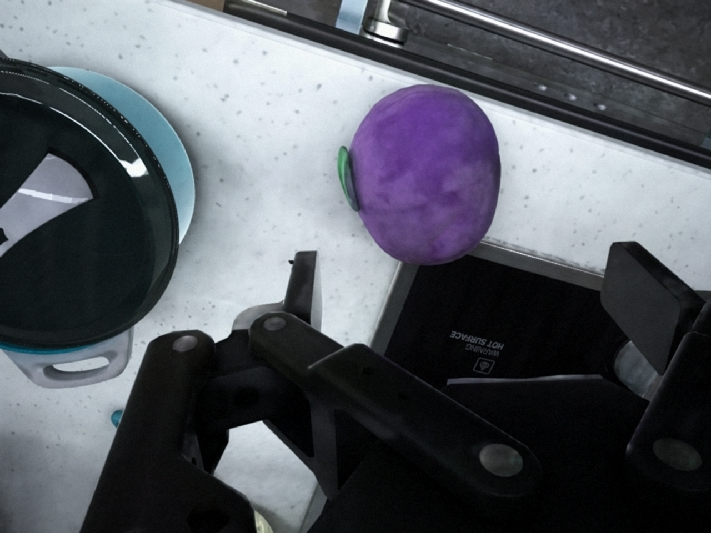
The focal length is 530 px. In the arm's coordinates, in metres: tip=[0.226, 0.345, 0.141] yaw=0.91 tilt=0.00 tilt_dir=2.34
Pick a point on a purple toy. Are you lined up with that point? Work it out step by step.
Purple toy: pixel (424, 143)
Spot straight below the gripper: (431, 201)
Error right in the picture ≈ -0.003 m
Error up in the picture ≈ 0.024 m
Picture right, in the arm's axes = (cos(yaw), sin(yaw)) = (cos(0.91), sin(0.91)) = (0.614, 0.790)
Picture up, in the arm's axes = (-sin(yaw), cos(yaw)) = (-0.790, 0.614)
Move = error right · picture right + error up · picture up = -0.003 · (0.614, 0.790) + 0.024 · (-0.790, 0.614) = (-0.021, 0.012) m
New position = tip + move = (0.226, 0.345) + (-0.021, 0.012) = (0.205, 0.357) m
Distance to move = √((-0.021)² + 0.012²) = 0.024 m
Lined up (within 0.02 m)? 0.024 ≥ 0.02, so no
